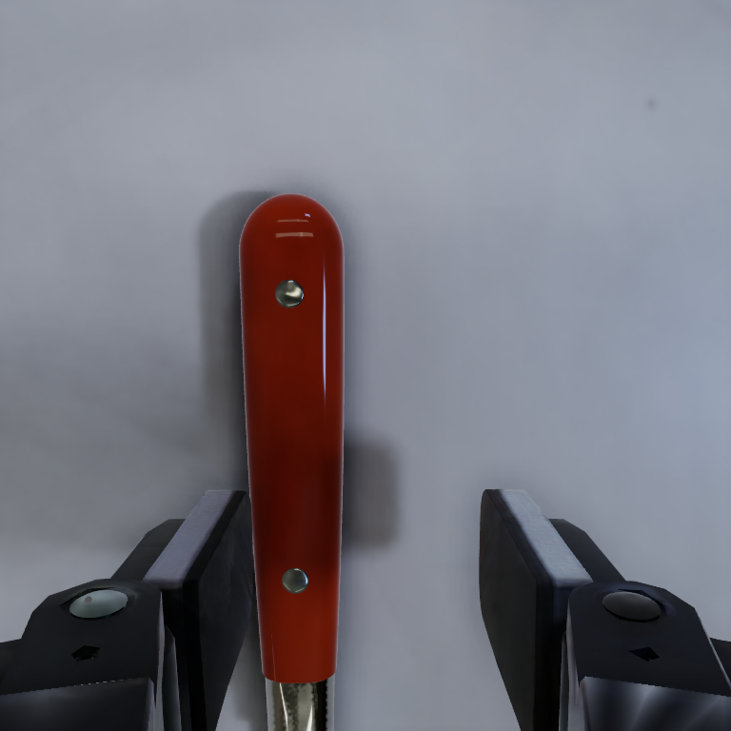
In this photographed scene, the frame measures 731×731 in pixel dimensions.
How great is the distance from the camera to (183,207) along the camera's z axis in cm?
12.9

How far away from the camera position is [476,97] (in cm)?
12.7

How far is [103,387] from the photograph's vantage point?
133 millimetres

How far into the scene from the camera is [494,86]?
0.127 m

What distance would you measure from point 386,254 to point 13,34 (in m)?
0.075

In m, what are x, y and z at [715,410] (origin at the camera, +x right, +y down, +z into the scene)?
(0.067, 0.009, 0.136)

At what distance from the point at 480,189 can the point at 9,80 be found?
85 mm

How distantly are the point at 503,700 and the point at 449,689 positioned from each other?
0.011 metres

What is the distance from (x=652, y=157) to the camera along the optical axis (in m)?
0.130

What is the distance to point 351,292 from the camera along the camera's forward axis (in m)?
0.131

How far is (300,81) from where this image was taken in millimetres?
126

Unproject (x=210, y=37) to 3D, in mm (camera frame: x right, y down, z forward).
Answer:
(-27, -57, 125)

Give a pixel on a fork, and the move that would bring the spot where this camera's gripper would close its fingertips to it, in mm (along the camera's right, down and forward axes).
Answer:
[288,405], offset (-13, -23, 3)

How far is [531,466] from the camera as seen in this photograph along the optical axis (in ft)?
0.449

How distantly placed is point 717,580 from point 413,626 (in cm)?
6.1
